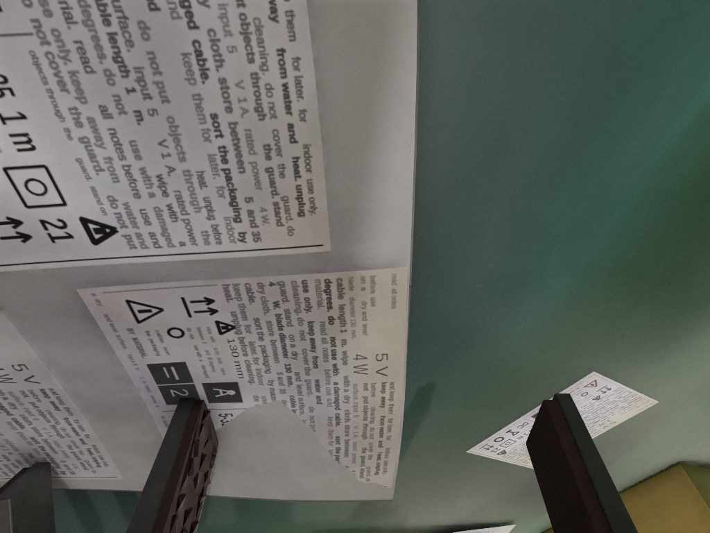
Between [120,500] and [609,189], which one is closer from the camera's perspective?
[609,189]

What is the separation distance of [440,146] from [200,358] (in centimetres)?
7.9

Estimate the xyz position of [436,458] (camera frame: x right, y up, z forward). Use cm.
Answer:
(4.4, -10.5, 25.1)

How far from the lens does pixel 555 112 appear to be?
0.390 ft

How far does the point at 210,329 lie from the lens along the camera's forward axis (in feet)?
0.307

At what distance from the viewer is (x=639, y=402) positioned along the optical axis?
0.781ft

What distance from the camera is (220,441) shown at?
0.122 metres

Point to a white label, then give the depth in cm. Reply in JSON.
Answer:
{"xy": [322, 359], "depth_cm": 10.0}

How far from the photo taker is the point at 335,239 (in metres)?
0.083

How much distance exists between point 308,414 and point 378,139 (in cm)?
7.1

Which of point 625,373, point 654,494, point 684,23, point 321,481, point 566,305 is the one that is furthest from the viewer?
point 654,494

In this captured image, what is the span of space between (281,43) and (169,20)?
0.57 inches

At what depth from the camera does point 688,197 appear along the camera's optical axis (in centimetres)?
14.6

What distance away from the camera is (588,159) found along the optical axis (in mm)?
131

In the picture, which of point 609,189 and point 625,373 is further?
point 625,373

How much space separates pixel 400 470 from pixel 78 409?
0.188 meters

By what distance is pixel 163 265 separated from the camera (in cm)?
8.4

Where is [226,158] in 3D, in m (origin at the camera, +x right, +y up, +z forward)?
(-0.020, 0.017, 0.072)
